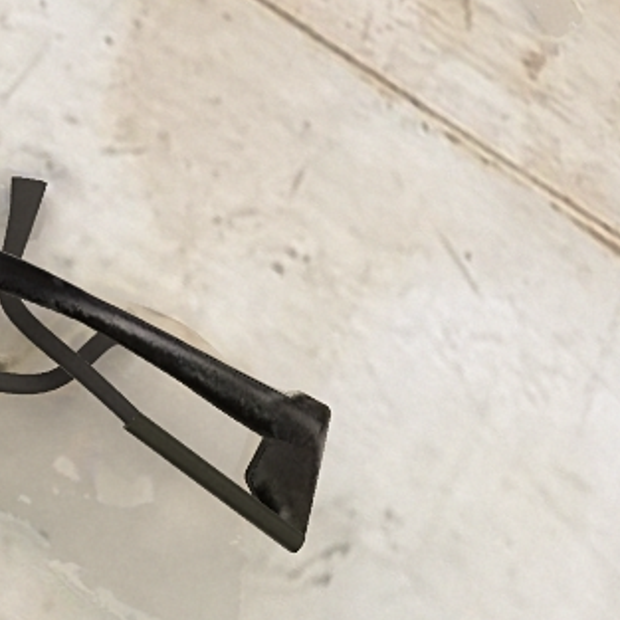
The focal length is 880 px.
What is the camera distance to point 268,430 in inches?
7.88

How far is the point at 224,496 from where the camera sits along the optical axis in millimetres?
201

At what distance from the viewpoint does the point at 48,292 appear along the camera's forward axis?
7.14 inches

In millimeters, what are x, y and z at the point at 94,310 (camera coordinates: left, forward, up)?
(45, 184, 0)

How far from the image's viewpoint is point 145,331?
187 mm

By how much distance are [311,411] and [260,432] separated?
0.041 ft

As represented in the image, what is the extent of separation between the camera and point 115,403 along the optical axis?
199mm

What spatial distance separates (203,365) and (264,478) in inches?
1.22

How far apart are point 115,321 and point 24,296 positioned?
0.063 ft

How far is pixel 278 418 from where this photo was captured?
199 mm

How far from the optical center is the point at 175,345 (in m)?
0.190

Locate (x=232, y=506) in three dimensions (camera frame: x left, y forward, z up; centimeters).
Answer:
(1.7, 20.2, -4.3)

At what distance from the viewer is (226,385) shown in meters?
0.194

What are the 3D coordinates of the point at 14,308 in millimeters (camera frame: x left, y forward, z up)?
(68, 202, 0)

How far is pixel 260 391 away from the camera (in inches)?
7.76
